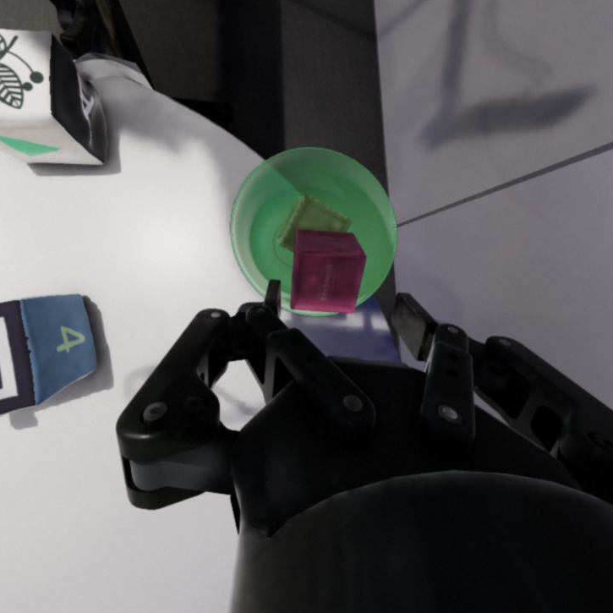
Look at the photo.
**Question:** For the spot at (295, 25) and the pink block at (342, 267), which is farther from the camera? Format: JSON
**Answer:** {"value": "spot at (295, 25)"}

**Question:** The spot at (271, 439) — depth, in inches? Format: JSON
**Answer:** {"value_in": 2.8}

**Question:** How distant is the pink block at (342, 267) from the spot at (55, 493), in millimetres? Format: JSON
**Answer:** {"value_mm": 338}

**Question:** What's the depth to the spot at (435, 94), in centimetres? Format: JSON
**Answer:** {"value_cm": 79.4}

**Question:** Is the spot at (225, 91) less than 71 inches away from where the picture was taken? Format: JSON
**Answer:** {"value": true}

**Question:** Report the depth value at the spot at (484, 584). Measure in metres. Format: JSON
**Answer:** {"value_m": 0.034}

